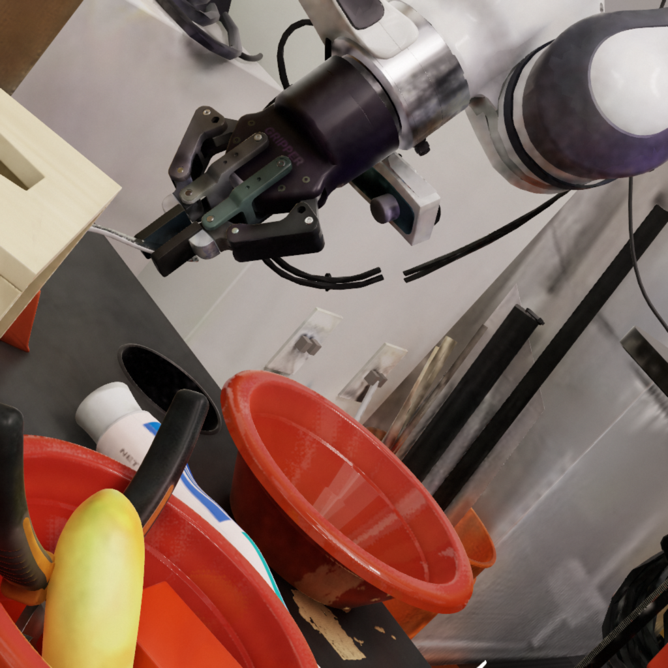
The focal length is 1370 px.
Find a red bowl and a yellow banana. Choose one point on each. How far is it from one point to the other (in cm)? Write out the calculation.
Red bowl: at (402, 531), depth: about 79.6 cm
Yellow banana: at (103, 550), depth: about 45.9 cm
Difference across the image: about 12.5 cm
Depth difference = 79.6 - 45.9 = 33.7 cm
Straight-line distance = sqrt(difference across the image^2 + depth difference^2) = sqrt(12.5^2 + 33.7^2) = 35.9 cm
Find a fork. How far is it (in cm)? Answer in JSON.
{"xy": [118, 235], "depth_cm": 83.8}
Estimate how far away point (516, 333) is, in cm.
213.7
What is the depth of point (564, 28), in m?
0.92
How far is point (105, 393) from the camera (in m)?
0.67
